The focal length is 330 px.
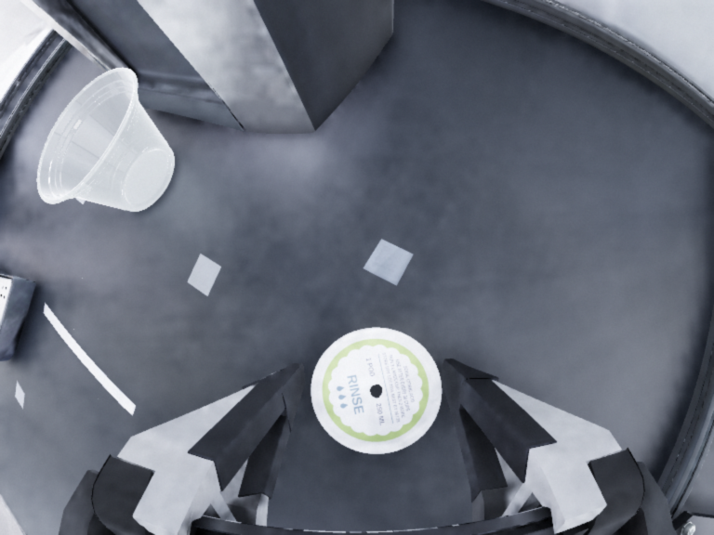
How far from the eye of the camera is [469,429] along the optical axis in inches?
4.13

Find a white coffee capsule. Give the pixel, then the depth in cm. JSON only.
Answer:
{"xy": [405, 411], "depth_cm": 11.8}

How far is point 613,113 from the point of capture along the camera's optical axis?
0.177 m

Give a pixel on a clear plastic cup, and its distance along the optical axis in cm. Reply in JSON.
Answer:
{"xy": [91, 159], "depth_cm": 18.1}

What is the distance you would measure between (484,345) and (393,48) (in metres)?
0.211

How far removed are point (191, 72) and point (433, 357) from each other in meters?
0.227

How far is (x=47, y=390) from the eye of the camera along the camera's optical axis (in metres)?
0.187

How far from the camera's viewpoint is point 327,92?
178mm

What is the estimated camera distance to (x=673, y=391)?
0.438ft

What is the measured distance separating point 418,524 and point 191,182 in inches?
10.00

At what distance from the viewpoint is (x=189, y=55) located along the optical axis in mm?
125

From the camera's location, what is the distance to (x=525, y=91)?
0.187 meters

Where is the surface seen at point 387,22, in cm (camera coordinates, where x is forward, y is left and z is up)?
(18.9, -2.1, 17.2)

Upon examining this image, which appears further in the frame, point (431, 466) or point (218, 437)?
point (431, 466)

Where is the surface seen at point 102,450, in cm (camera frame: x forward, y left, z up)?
(17.1, 19.1, -13.7)

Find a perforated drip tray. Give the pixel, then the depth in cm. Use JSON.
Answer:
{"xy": [17, 313], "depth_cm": 19.0}

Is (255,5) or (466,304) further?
(466,304)

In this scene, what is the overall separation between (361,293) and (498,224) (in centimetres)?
8.5

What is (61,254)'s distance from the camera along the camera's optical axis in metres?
0.211

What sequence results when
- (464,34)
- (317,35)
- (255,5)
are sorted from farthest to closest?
(464,34)
(317,35)
(255,5)
